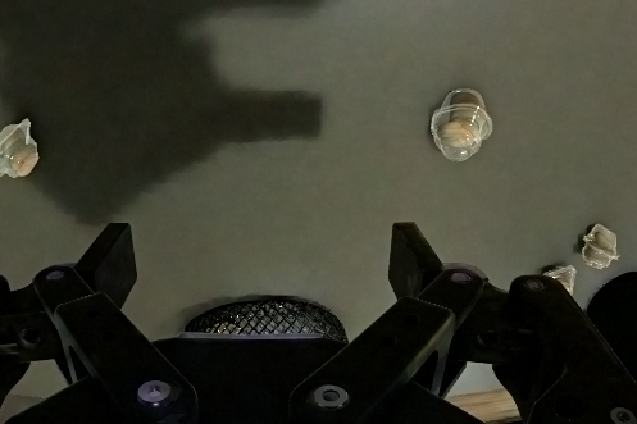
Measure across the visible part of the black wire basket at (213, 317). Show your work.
True size ≈ 13.1 cm
Edges: (202, 313), (340, 322)
Size in the image = sqrt((340 - 202)^2 + (322 - 313)^2) = 138 px
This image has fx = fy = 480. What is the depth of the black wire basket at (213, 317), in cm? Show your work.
Depth = focal length * true size / size in the image = 480 * 13.1 / 138 = 45.6 cm
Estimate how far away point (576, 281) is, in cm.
42.7
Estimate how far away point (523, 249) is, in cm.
40.1
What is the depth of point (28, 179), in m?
0.358
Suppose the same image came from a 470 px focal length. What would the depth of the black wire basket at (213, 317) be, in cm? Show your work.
Depth = focal length * true size / size in the image = 470 * 13.1 / 138 = 44.6 cm
